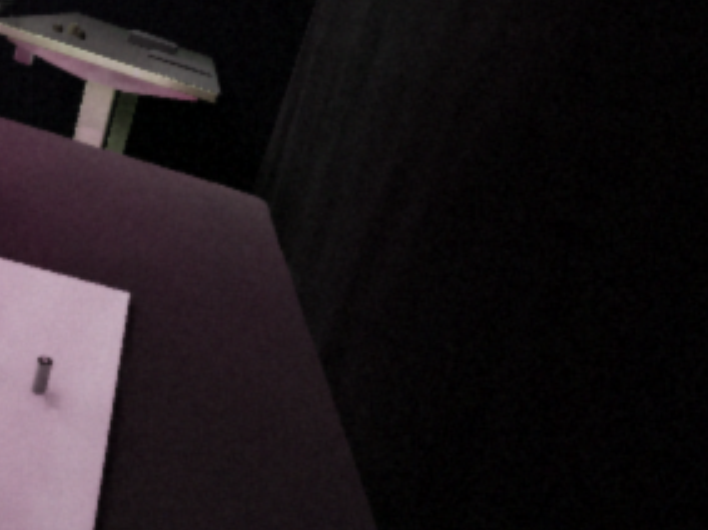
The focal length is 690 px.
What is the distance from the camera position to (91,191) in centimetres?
67.5

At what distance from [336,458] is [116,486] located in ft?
0.454

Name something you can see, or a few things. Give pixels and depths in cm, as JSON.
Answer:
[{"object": "desk", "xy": [103, 56], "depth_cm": 168.6}]

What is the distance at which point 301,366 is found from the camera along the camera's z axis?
0.482 metres

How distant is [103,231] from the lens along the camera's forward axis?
580 mm

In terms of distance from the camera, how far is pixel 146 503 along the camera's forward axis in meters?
0.281

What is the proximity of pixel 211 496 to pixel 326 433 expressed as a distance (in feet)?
0.367

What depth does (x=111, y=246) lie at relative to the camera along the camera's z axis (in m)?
0.553

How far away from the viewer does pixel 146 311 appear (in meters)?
0.463

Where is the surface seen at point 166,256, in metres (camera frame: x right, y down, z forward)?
(-0.165, -0.007, 0.582)

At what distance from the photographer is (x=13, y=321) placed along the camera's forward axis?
365 mm

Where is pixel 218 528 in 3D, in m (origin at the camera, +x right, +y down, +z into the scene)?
(-0.060, 0.115, 0.287)

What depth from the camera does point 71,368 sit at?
0.344m

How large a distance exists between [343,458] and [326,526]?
2.65 inches
